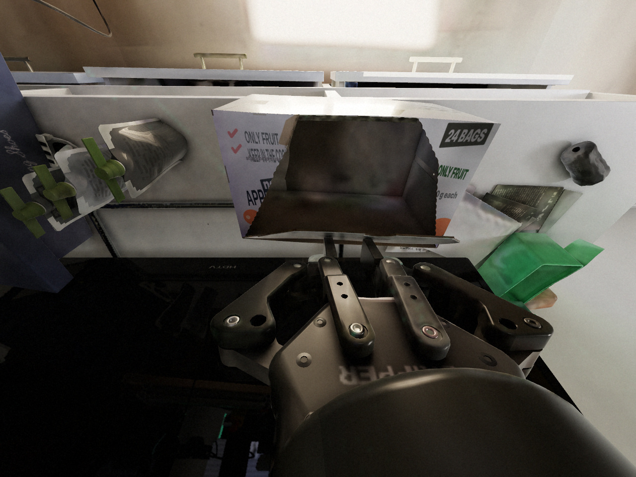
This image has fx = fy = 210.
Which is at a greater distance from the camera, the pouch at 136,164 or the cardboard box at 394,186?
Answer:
Of the pouch at 136,164 and the cardboard box at 394,186, the one farther from the camera is the cardboard box.
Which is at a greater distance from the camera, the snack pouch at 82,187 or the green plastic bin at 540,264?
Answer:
Of the snack pouch at 82,187 and the green plastic bin at 540,264, the one farther from the camera is the green plastic bin.
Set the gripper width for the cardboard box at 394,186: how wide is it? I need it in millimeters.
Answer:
The real width of the cardboard box at 394,186 is about 155 mm.
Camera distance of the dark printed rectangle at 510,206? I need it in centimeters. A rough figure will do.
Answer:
The z-distance from the camera to the dark printed rectangle at 510,206 is 37 cm.
